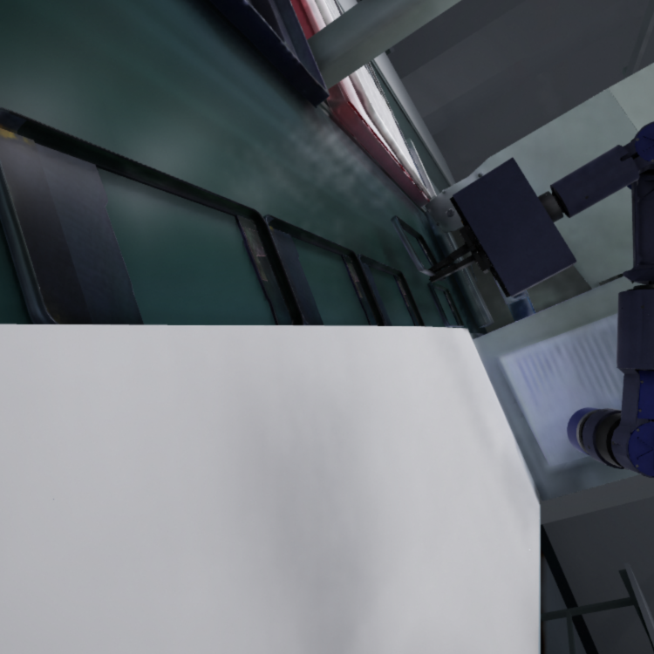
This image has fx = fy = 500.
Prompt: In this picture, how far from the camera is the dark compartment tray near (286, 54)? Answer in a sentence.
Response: The dark compartment tray near (286, 54) sits about 47.7 cm away.

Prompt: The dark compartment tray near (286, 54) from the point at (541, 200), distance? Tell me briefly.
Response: Around 33.9 cm, point to point.

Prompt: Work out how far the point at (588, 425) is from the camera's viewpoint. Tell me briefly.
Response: About 63.9 cm.

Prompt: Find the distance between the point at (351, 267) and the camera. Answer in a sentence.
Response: It's about 44.6 cm away.

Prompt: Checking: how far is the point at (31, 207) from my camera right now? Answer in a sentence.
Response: Its depth is about 15.7 cm.

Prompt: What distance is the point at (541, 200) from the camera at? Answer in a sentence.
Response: That's 59.7 cm.

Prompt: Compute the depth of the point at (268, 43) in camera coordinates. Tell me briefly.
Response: Maybe 45.5 cm.

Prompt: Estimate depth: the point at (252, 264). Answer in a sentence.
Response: The depth is 27.9 cm.

